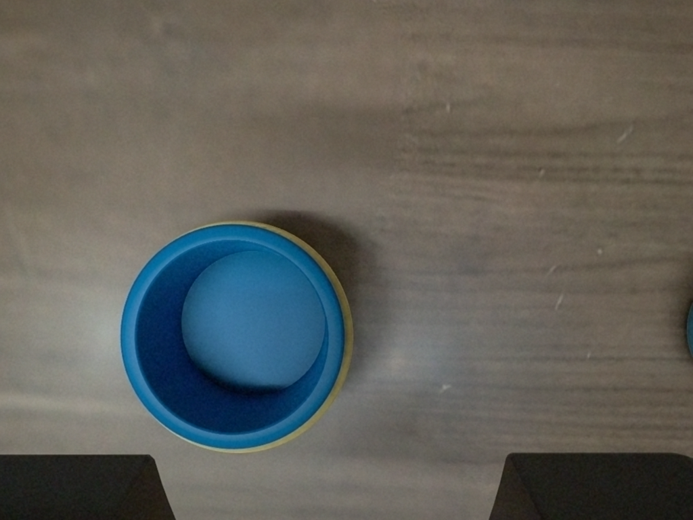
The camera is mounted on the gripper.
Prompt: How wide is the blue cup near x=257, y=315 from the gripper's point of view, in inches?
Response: I'd say 3.2 in.

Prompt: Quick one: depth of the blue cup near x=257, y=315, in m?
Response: The camera is 0.210 m from the blue cup near x=257, y=315.

